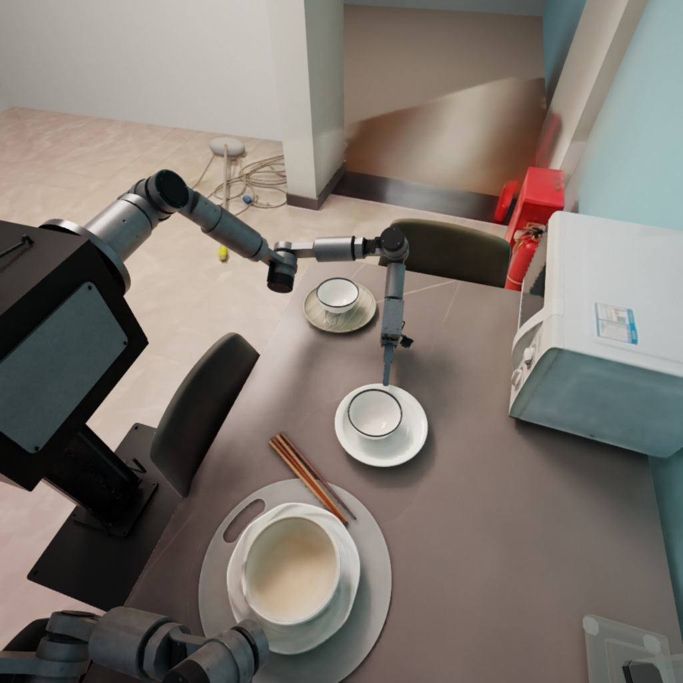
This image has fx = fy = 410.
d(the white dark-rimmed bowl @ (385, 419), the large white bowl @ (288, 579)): 365 mm
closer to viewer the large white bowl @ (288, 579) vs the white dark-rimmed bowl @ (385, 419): The large white bowl
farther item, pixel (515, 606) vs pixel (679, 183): Pixel (679, 183)
